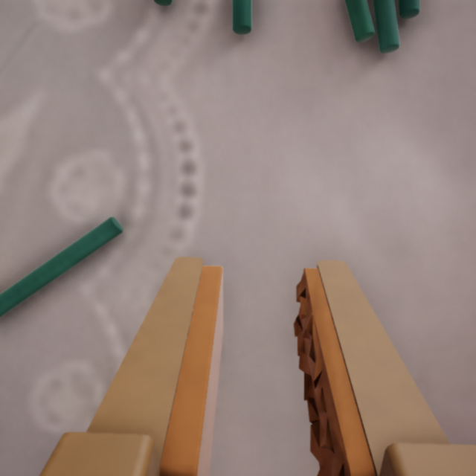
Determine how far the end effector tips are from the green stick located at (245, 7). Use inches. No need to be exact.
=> 3in.
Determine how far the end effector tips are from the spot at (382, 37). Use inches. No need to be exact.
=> 3in.
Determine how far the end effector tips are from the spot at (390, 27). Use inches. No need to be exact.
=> 3in.
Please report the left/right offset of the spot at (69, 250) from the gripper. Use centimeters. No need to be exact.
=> Left 5cm.
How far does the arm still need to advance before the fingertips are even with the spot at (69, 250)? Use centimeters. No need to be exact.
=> 4cm.
